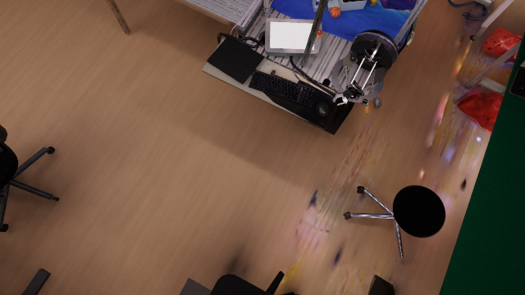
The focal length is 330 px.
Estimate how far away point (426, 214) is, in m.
1.88
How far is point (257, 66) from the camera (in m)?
1.84
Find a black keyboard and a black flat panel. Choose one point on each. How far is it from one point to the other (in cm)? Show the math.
Black keyboard: pixel (296, 93), depth ≈ 177.5 cm
Black flat panel: pixel (230, 58), depth ≈ 183.1 cm
Difference in the image plane ≈ 41.4 cm
Depth difference = 183.1 − 177.5 = 5.6 cm
Straight-line distance = √(difference in the image plane² + depth difference²) = √(41.4² + 5.6²) = 41.8 cm
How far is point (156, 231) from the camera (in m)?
2.28
